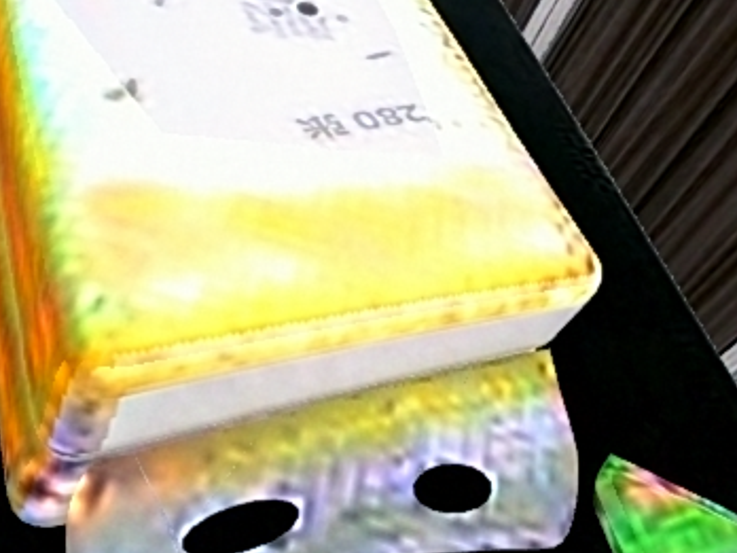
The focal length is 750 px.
A string stretched from the spot at (572, 39) to the spot at (653, 515) would measure 87.2 cm.
Looking through the camera, the spot at (653, 515) is about 21.1 cm away.
The z-distance from the camera to the spot at (486, 75) is 35.7 cm.
When the spot at (214, 443) and the spot at (572, 337) are compared by camera distance, the farther is the spot at (572, 337).
As the crow flies, the spot at (733, 75) to the spot at (572, 337) is 61.9 cm.
